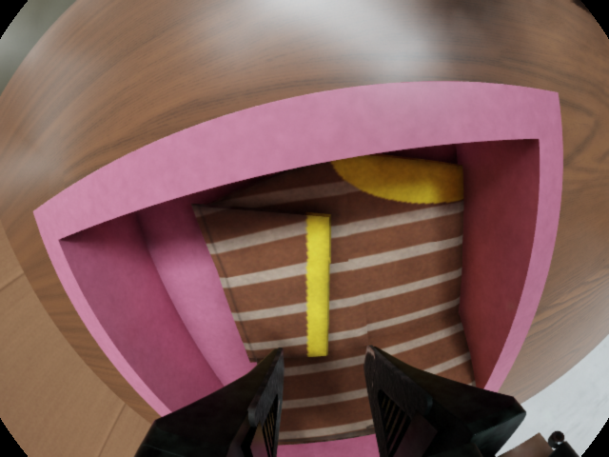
The spot at column 322, row 184 — depth? Tell me briefly.
Answer: Depth: 13.9cm.
Give the depth of the spot at column 517, row 195 relative to the camera. Tell me briefly.
Answer: I'd estimate 9.0cm.
In this picture, how far from the camera is the spot at column 69, row 330? Tell me briefly.
Answer: Approximately 23.0cm.
Guess how far the spot at column 522, row 206 is from the lens. Tell me briefly.
Answer: Approximately 8.7cm.
I need to know if the spot at column 278, row 89 is closer than 10cm to the camera. (yes/no)
Answer: no
Checking: how far is the spot at column 255, row 57 from the spot at column 322, row 184? Tell me briefly.
Answer: Around 9.3cm.
I'd like the distance from the camera to the spot at column 255, row 57. Tell me briefly.
Answer: It's 12.8cm away.
